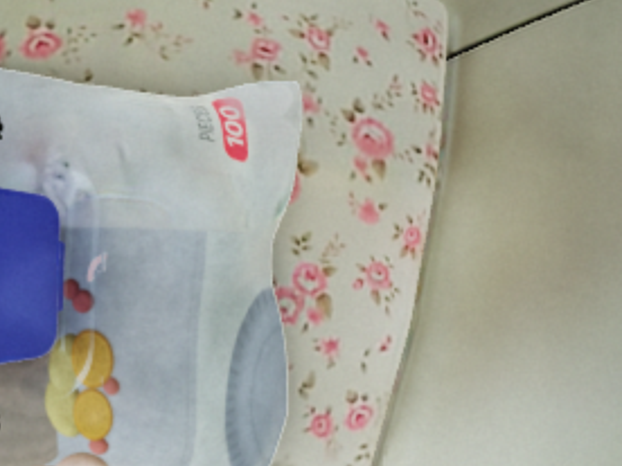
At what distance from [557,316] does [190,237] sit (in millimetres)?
184

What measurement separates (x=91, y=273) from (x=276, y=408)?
0.112m

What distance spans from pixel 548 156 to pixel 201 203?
0.197m

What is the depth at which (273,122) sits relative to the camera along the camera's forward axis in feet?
0.804

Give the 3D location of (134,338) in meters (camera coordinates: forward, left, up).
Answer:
(0.199, 0.071, -0.042)

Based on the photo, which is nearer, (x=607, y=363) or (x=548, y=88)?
(x=607, y=363)

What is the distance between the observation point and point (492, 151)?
1.063ft

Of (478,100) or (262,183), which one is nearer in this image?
(262,183)

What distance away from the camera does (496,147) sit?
321 millimetres

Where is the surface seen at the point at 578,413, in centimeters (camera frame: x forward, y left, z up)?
(21.8, -13.0, -7.7)

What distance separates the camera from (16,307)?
176 millimetres

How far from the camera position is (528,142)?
11.74 inches

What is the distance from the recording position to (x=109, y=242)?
202 millimetres

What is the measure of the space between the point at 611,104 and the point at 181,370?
10.06 inches

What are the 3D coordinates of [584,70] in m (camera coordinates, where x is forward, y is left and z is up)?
(0.270, -0.161, 0.095)

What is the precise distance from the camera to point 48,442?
0.189 meters

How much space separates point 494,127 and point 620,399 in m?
0.186

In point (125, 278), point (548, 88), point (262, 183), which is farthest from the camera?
point (548, 88)

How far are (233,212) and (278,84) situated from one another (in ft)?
0.226

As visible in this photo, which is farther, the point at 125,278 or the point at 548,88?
the point at 548,88

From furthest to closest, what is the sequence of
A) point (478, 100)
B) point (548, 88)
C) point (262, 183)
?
point (478, 100), point (548, 88), point (262, 183)

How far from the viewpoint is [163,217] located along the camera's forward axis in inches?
8.26

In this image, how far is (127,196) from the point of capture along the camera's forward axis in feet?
0.674
